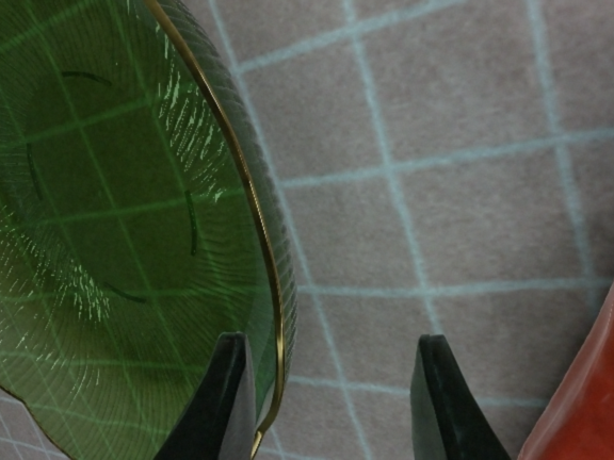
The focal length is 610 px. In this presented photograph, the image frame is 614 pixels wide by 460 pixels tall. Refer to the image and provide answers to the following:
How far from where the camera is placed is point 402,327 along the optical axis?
0.195 metres

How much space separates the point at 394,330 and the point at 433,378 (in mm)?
85

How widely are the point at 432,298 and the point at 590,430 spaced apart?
0.194 feet

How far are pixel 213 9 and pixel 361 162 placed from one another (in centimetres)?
6.8

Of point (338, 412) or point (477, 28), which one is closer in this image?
point (477, 28)

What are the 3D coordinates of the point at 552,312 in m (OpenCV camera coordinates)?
(0.068, 0.023, 0.165)

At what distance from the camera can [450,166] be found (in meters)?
0.164

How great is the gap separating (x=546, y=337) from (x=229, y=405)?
10.0 cm

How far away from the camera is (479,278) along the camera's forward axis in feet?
0.568

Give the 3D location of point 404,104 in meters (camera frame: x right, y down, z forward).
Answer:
(0.027, -0.034, 0.164)

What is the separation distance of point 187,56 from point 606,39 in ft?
0.318

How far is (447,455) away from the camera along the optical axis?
10.0 centimetres

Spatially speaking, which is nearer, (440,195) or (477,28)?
(477,28)

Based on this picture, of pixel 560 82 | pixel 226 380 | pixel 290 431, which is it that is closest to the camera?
pixel 226 380

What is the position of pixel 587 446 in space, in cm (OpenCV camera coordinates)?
(6.6, 5.1, 14.0)

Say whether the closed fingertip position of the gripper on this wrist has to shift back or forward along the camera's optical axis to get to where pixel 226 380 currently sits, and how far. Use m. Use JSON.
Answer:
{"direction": "back", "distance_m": 0.019}

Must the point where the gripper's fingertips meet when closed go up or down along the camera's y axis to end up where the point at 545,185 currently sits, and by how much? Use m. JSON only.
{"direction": "up", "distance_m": 0.040}

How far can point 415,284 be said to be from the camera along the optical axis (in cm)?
18.5

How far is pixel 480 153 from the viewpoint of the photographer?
157mm

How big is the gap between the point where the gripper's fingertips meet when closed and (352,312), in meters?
0.073

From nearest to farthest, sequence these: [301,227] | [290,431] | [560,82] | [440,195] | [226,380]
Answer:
[226,380]
[560,82]
[440,195]
[301,227]
[290,431]

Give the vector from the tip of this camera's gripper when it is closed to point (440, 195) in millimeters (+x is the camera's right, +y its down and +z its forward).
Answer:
(31, -38, 33)

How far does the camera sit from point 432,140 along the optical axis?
0.163m

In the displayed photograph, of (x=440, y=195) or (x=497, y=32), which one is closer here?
(x=497, y=32)

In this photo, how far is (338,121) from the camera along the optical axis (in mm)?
178

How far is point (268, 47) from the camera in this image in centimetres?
18.3

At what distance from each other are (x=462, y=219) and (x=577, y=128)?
41mm
